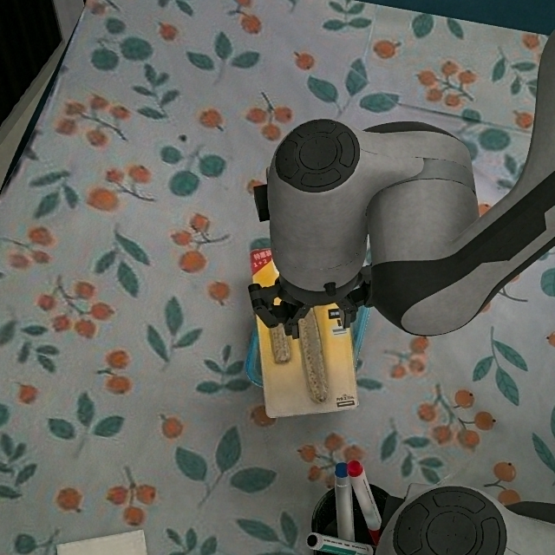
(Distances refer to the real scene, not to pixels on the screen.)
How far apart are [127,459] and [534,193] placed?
2.138 feet

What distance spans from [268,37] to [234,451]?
522 mm

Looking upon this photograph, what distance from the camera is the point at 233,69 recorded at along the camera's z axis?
196.6 centimetres

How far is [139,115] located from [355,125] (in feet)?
0.83

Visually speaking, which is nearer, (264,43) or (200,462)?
(200,462)

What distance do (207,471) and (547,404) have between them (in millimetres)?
370

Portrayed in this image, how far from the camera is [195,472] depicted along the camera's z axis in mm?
1753

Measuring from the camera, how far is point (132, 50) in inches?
77.97

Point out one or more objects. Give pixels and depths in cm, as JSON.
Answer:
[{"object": "blue lid", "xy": [253, 374], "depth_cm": 174.7}, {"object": "white marker", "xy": [369, 510], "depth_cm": 164.9}]

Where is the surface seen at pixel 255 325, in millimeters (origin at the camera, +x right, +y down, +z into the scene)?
(-24, 51, 1776)

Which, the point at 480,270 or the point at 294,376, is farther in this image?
the point at 294,376

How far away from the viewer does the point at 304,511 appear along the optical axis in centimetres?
173.3

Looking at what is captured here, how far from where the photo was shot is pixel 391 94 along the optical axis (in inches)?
76.69

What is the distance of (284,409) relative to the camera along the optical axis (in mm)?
1727

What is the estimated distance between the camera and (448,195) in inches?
54.70

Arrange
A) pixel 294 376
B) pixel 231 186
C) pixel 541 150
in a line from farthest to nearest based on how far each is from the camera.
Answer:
pixel 231 186, pixel 294 376, pixel 541 150

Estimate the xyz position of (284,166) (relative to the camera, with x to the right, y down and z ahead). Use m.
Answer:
(0.005, -0.092, 1.376)

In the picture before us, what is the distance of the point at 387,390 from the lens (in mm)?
1789
